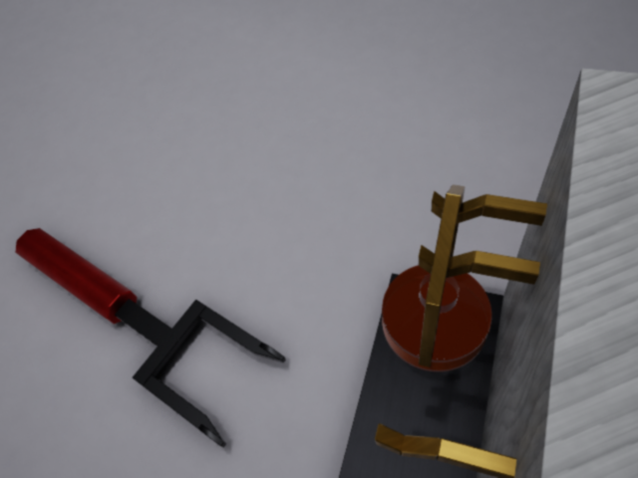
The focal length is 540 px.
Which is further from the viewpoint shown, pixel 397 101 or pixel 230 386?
pixel 397 101

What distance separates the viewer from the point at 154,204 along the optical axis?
0.995 ft

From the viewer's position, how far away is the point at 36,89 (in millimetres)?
368

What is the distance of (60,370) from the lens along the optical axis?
0.854 feet

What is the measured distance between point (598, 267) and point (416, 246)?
16.4 cm

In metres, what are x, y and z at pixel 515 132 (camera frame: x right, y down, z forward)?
(0.106, -0.057, 0.291)

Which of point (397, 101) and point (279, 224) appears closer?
point (279, 224)

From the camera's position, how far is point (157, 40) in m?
0.38

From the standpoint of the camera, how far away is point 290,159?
305 millimetres

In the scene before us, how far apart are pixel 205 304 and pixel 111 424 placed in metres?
0.07

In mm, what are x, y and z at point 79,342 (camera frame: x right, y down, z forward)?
(-117, 50, 267)

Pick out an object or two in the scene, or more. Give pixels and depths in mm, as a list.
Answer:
- flask (432, 325): 154 mm
- fork (46, 252): 275 mm

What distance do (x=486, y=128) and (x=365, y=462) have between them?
0.18 meters

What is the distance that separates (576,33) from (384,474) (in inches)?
10.75

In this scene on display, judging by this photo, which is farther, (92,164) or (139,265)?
(92,164)

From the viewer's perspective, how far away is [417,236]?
0.880 feet

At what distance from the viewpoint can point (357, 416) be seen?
221 millimetres

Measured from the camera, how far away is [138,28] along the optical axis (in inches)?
15.19
